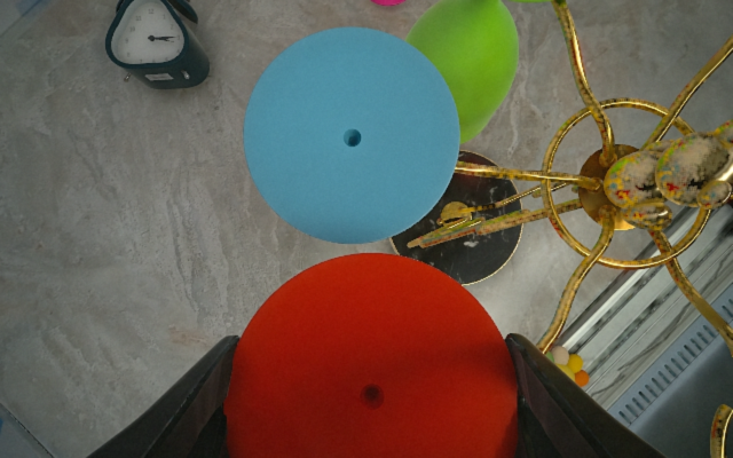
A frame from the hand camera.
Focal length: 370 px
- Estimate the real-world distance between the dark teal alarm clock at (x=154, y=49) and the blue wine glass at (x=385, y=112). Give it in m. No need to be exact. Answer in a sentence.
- A string stretched from the dark teal alarm clock at (x=154, y=49) to the blue wine glass at (x=385, y=112) would measure 0.38 metres.
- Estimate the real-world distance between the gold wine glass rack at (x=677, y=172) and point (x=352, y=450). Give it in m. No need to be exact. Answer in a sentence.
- A string stretched from the gold wine glass rack at (x=677, y=172) to point (x=352, y=450) would measure 0.12 metres.
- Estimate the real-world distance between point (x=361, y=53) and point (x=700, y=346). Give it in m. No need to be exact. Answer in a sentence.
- A string stretched from point (x=361, y=53) to point (x=700, y=346) would measure 0.54 metres.
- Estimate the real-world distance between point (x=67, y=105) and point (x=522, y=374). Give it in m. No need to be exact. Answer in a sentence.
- A string stretched from point (x=67, y=105) to point (x=522, y=374) would measure 0.55 metres.
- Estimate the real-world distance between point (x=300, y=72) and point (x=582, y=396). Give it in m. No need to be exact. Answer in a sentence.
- A string stretched from point (x=300, y=72) to point (x=582, y=396) would measure 0.12 metres.
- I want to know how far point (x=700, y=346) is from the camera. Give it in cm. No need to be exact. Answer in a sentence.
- Point (x=700, y=346) sits 44 centimetres from the camera.
